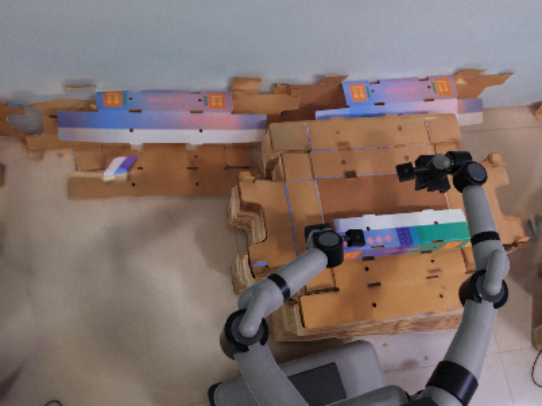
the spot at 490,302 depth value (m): 1.30
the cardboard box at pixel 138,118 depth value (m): 1.82
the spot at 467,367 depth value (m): 1.23
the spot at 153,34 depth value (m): 1.62
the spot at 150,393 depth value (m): 1.79
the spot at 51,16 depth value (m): 1.50
